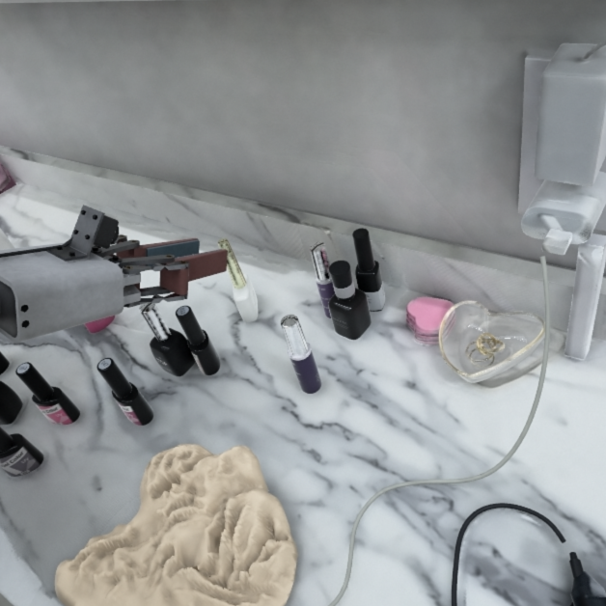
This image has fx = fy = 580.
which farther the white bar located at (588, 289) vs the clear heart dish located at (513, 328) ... the clear heart dish
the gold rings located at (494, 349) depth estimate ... 49.9 cm
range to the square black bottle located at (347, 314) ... 53.6 cm
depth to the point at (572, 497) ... 41.2 cm
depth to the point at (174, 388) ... 57.0 cm
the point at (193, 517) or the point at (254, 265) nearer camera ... the point at (193, 517)
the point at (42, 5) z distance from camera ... 64.5 cm
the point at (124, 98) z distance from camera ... 67.9 cm
